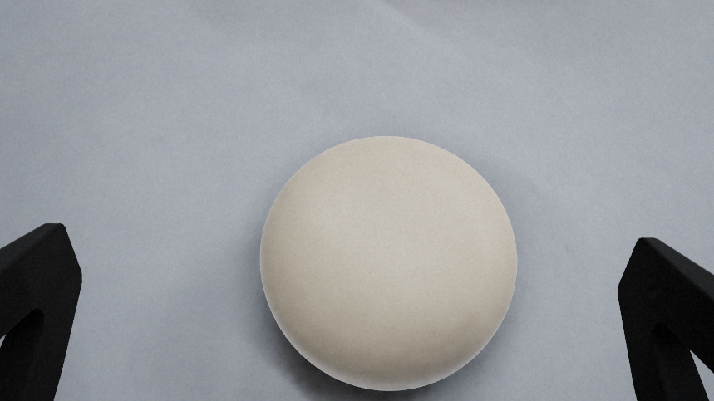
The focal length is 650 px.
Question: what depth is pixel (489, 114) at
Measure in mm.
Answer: 223 mm

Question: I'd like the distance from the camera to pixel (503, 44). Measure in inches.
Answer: 9.3 in

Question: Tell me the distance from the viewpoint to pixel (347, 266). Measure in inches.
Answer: 6.2 in

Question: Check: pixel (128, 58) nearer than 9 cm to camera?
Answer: no

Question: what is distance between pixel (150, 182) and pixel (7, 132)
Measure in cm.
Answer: 5.2 cm

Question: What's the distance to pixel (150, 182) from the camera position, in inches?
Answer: 8.3 in

